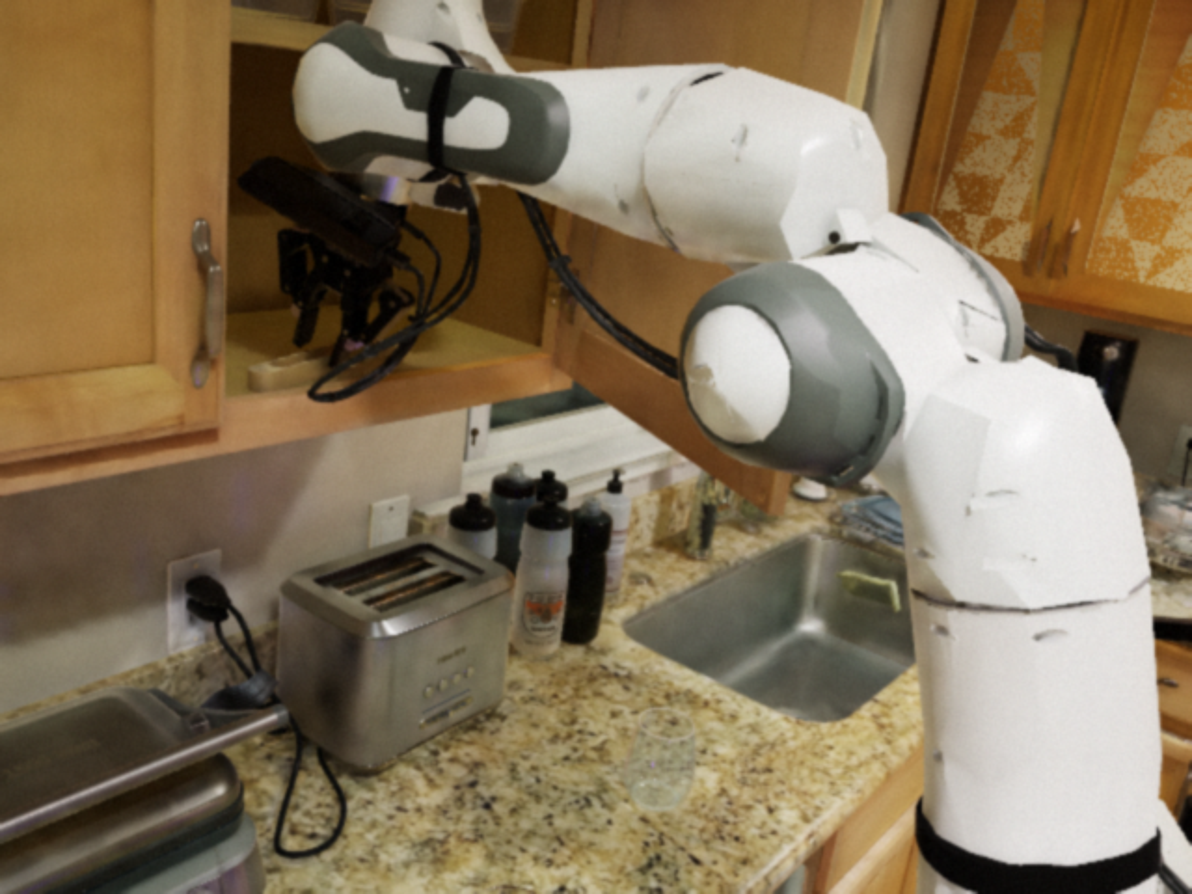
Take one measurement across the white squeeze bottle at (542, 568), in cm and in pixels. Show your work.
True span ≈ 23.9 cm
Edges: (533, 655), (551, 495)
Span in pixels = √((551 - 533)² + (655 - 495)²) = 161 px
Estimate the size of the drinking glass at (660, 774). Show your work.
True span ≈ 11.7 cm
Edges: (660, 707), (660, 811)
Span in pixels = 811 - 707 = 104 px
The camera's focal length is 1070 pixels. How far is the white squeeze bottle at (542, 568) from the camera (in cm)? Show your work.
Distance = focal length × true span / span in pixels = 1070 × 23.9 / 161 = 158.8 cm
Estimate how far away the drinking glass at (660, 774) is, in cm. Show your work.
Distance = focal length × true span / span in pixels = 1070 × 11.7 / 104 = 120.4 cm
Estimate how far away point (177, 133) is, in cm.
75.1
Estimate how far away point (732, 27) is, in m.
0.85
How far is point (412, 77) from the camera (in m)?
0.68
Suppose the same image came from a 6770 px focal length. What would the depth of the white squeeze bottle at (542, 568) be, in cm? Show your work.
Distance = focal length × true span / span in pixels = 6770 × 23.9 / 161 = 1005.0 cm
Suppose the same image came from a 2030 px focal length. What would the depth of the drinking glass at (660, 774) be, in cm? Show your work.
Distance = focal length × true span / span in pixels = 2030 × 11.7 / 104 = 228.4 cm
